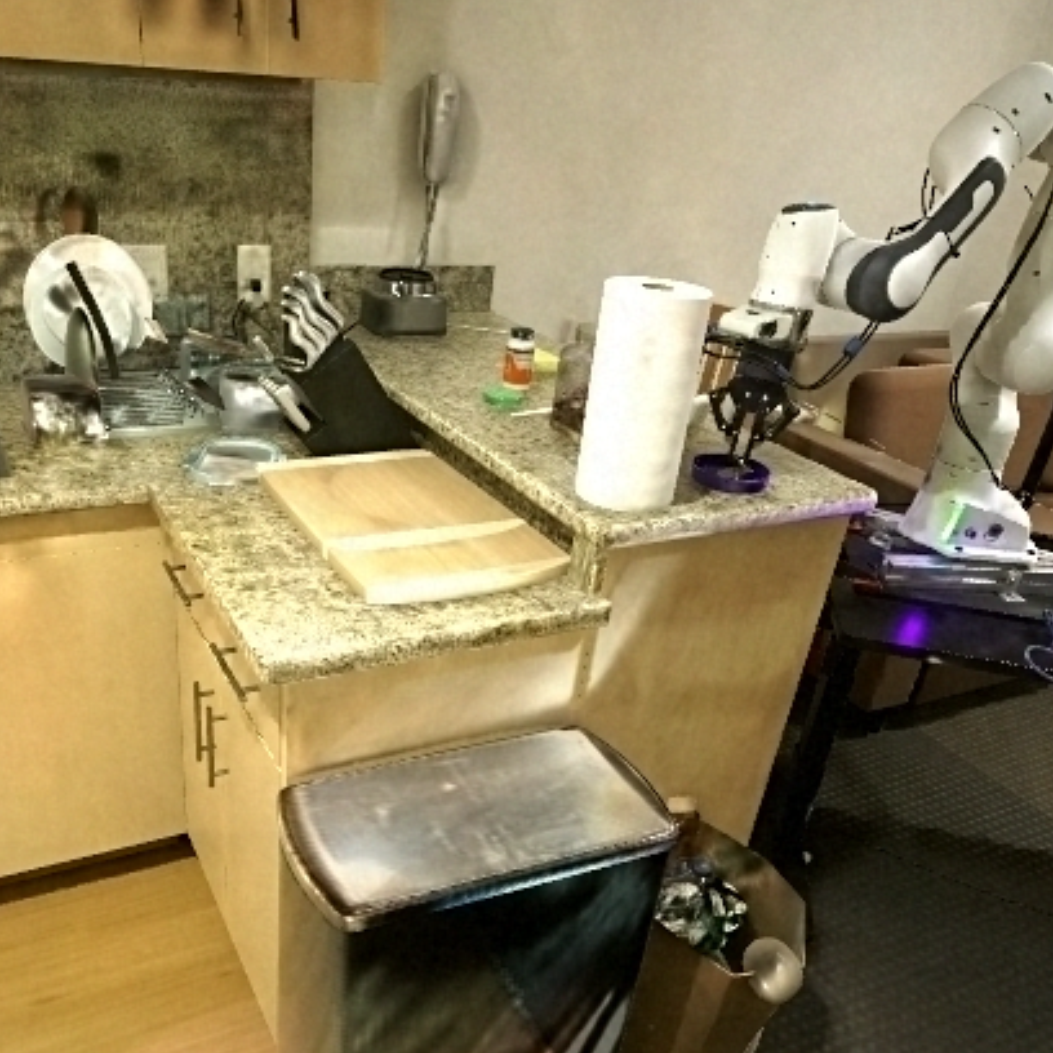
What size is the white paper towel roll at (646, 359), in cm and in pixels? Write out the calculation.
Real span ≈ 29.8 cm
Edge pixels: (622, 510), (660, 278)
Span in the image = sqrt((660 - 622)^2 + (510 - 278)^2) = 235 px
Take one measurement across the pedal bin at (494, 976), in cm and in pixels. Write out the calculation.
Real span ≈ 49.5 cm
Edge pixels: (279, 985), (634, 988)
Span in the image = sqrt((634 - 279)^2 + (988 - 985)^2) = 355 px
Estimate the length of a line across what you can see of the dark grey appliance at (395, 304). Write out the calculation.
Real span ≈ 18.2 cm
Edge pixels: (361, 304), (448, 304)
Span in the image = 448 - 361 = 87 px
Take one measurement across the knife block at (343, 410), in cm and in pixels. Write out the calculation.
Real span ≈ 16.5 cm
Edge pixels: (299, 438), (383, 387)
Span in the image = sqrt((383 - 299)^2 + (438 - 387)^2) = 98 px
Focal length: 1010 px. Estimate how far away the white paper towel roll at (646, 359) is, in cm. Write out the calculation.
Depth = focal length * real span / span in the image = 1010 * 29.8 / 235 = 128.1 cm
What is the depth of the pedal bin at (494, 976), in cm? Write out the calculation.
Depth = focal length * real span / span in the image = 1010 * 49.5 / 355 = 140.8 cm
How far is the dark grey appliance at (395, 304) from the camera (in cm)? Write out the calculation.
Depth = focal length * real span / span in the image = 1010 * 18.2 / 87 = 211.3 cm
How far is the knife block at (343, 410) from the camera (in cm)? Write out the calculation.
Depth = focal length * real span / span in the image = 1010 * 16.5 / 98 = 170.1 cm
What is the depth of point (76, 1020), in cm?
174.4
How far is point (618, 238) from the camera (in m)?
2.50
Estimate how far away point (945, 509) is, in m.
1.72
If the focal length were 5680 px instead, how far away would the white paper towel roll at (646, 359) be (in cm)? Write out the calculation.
Depth = focal length * real span / span in the image = 5680 * 29.8 / 235 = 720.3 cm
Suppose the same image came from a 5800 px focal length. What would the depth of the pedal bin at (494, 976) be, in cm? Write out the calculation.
Depth = focal length * real span / span in the image = 5800 * 49.5 / 355 = 808.7 cm
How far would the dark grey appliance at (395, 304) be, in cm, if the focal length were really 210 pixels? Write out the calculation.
Depth = focal length * real span / span in the image = 210 * 18.2 / 87 = 43.9 cm
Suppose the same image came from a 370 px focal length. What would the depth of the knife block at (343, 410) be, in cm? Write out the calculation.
Depth = focal length * real span / span in the image = 370 * 16.5 / 98 = 62.3 cm
